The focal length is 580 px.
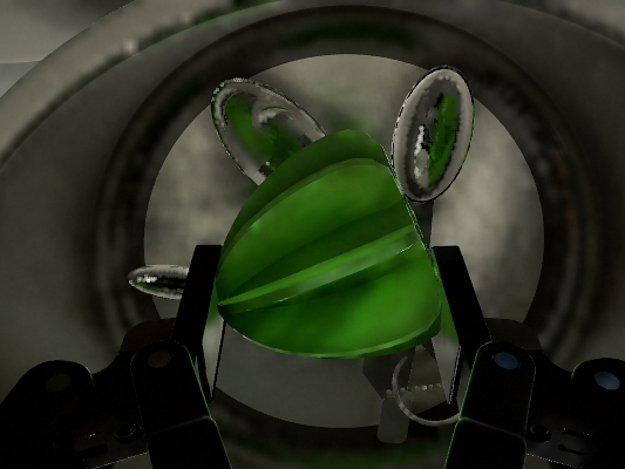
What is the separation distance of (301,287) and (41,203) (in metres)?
0.06

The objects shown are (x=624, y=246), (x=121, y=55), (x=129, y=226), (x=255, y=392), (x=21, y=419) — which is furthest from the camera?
(x=255, y=392)

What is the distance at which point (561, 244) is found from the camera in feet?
0.64

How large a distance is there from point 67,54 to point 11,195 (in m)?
0.04

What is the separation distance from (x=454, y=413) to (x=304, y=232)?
0.382 feet

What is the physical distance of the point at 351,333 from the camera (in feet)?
0.43

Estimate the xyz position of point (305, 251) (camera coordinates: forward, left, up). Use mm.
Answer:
(139, 2, -4)

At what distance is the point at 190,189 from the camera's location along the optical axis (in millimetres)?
188

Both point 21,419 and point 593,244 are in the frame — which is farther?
point 593,244

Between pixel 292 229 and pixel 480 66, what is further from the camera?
pixel 480 66

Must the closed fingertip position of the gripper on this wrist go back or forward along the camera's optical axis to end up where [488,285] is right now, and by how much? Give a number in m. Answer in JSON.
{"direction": "forward", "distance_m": 0.034}

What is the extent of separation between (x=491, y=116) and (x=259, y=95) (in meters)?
0.07

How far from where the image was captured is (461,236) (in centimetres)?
19.3

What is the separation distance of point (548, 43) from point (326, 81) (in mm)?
76

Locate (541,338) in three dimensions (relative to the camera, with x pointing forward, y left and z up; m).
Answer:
(0.204, -0.080, -0.036)

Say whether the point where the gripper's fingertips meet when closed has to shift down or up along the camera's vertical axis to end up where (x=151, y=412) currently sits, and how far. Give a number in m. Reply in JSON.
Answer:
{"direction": "down", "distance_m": 0.024}

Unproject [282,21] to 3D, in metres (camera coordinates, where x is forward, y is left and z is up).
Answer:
(0.166, 0.009, 0.061)

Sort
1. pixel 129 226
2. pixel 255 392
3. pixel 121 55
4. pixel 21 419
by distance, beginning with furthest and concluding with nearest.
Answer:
pixel 255 392 > pixel 129 226 > pixel 21 419 > pixel 121 55

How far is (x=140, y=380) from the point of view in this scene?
0.370 ft

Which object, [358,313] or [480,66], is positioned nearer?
[358,313]

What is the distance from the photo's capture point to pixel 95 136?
0.14m

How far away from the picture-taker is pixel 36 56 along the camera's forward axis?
0.14m

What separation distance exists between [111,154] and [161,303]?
55mm

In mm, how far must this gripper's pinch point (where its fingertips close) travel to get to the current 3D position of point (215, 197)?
47

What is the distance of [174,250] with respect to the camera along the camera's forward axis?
0.638 feet

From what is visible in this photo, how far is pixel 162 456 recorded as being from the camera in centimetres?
9.4

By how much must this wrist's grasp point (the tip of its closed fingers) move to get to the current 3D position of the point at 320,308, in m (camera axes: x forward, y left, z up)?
(-0.026, 0.002, -0.009)
